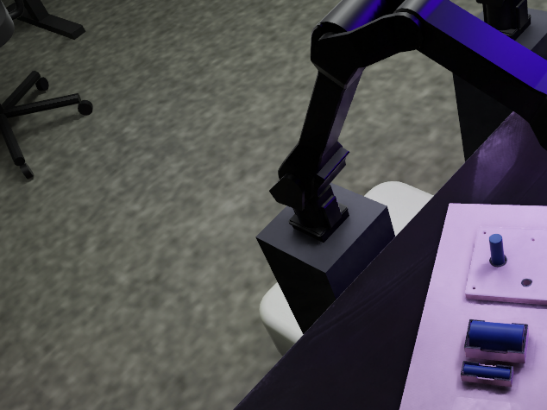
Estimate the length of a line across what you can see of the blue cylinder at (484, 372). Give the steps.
Real size ≈ 4.9 cm
Opposite edges: (464, 370), (509, 375)
Size in the image = √((509 - 464)² + (375 - 370)²) = 45 px
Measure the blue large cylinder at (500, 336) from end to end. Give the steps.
Real size ≈ 6.1 cm
Opposite edges: (468, 334), (524, 338)
Size in the image = √((524 - 468)² + (338 - 334)²) = 56 px
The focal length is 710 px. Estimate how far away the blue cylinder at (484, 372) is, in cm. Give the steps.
Distance = focal length · real size / size in the image = 710 · 4.9 / 45 = 77.3 cm
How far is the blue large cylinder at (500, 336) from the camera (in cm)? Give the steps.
Distance = focal length · real size / size in the image = 710 · 6.1 / 56 = 77.3 cm
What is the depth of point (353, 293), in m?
0.922
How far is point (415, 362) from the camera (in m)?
0.824
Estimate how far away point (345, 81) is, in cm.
69.9
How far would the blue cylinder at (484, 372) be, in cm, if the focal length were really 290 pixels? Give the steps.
Distance = focal length · real size / size in the image = 290 · 4.9 / 45 = 31.6 cm
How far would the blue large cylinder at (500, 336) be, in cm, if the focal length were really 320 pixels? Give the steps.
Distance = focal length · real size / size in the image = 320 · 6.1 / 56 = 34.9 cm
